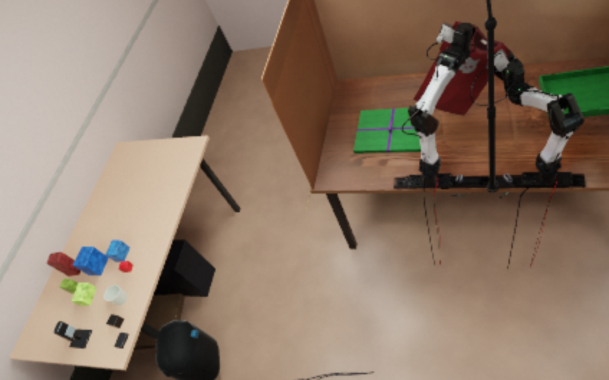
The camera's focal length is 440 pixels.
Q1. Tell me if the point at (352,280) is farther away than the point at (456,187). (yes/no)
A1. yes

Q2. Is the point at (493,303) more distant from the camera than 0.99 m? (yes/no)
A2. yes

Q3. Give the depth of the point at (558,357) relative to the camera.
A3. 2.14 m

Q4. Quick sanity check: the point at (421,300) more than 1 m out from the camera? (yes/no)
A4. yes

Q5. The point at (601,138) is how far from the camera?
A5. 1.94 m

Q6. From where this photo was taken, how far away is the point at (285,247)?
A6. 3.02 m

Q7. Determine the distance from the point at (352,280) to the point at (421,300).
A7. 0.44 m

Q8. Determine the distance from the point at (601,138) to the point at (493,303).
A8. 1.02 m

